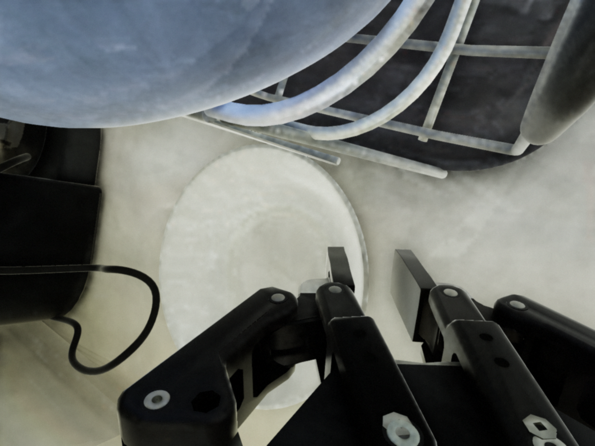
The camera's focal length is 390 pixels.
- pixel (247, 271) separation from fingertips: 0.09 meters.
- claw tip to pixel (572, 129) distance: 0.10 meters.
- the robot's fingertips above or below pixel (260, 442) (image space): Above.
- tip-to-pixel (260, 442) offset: 0.05 meters to the left; 0.13 meters down; 0.03 meters forward.
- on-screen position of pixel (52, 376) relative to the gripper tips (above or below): Below.
